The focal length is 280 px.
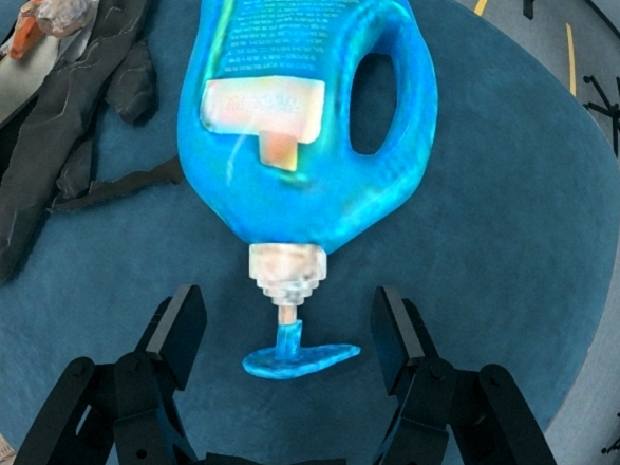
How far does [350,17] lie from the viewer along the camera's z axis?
109 millimetres

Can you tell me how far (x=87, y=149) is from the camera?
0.491ft

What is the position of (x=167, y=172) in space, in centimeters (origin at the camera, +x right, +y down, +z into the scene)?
(-8.7, -3.7, 15.2)

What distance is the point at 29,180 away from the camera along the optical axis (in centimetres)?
12.9

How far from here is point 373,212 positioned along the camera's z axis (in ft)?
0.390

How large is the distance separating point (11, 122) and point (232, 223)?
311 mm

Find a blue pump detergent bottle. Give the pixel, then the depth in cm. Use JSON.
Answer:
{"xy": [249, 166], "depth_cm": 10.4}

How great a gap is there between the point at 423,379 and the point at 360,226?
0.236 ft

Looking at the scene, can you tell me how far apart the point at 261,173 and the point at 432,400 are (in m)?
0.096

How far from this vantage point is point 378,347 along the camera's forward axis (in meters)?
0.097

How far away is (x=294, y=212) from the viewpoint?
0.364 feet

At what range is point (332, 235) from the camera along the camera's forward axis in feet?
0.380

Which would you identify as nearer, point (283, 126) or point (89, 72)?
point (283, 126)

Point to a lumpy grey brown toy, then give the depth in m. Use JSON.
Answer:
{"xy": [69, 26], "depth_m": 0.136}

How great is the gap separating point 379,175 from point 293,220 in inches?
1.63

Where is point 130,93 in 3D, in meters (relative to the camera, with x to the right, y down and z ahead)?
(-0.120, -0.094, 0.143)

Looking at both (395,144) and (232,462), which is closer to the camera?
(232,462)

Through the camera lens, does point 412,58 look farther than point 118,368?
Yes

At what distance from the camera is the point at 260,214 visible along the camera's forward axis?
109 millimetres
